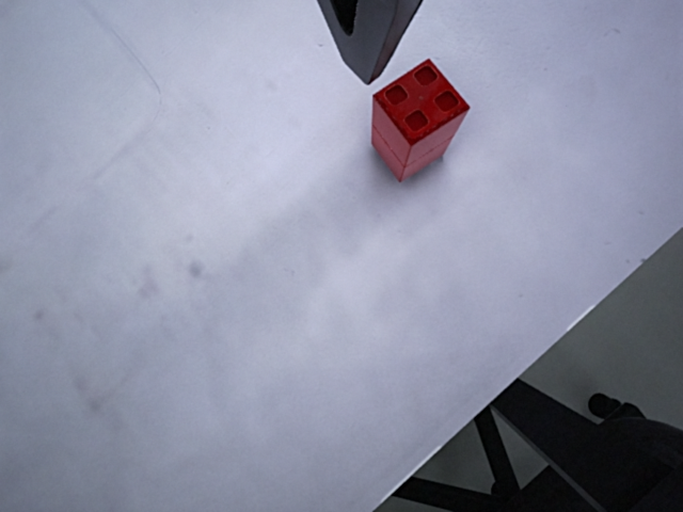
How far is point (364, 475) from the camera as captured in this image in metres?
0.131

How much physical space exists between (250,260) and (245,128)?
0.087m

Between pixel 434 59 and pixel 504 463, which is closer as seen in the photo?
pixel 434 59

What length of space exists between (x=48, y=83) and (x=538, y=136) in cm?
33.4

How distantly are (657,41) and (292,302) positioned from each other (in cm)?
25.7

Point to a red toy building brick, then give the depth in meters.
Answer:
(418,101), 0.111 meters

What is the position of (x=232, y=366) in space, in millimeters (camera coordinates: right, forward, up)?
(-62, 145, -63)

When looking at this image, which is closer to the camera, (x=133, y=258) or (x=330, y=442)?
(x=330, y=442)

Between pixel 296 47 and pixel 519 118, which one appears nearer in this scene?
pixel 519 118

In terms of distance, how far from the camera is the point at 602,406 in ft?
1.940

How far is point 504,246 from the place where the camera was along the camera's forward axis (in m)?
0.139

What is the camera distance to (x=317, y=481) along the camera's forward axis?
13.3cm

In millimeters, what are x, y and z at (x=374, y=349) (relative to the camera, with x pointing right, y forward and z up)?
(18, 139, -51)

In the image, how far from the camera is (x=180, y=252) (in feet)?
0.518

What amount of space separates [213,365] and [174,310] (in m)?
0.041

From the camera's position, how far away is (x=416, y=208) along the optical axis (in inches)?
5.77

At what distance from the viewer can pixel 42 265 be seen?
166 millimetres

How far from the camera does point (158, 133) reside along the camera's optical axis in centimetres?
17.1
